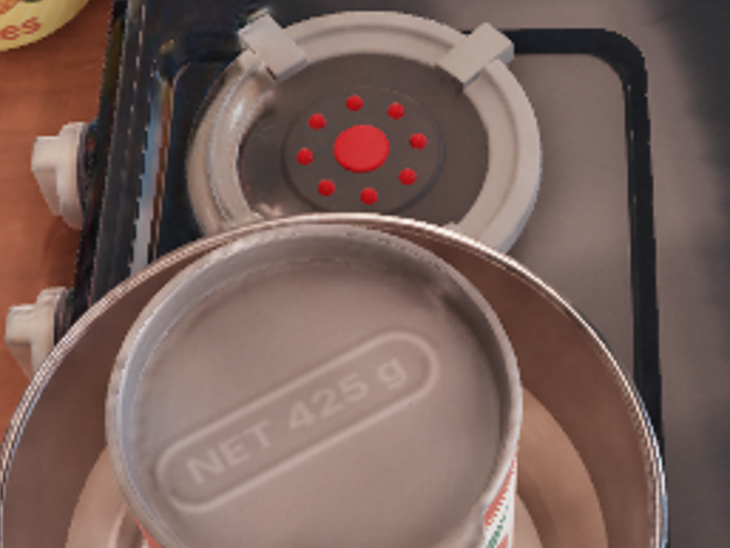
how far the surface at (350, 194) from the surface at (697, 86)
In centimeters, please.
8.6
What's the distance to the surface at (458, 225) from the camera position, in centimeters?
38.5
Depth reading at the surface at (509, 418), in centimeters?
26.5
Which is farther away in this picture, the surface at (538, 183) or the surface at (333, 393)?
surface at (538, 183)
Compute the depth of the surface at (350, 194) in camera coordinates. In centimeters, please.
38.9
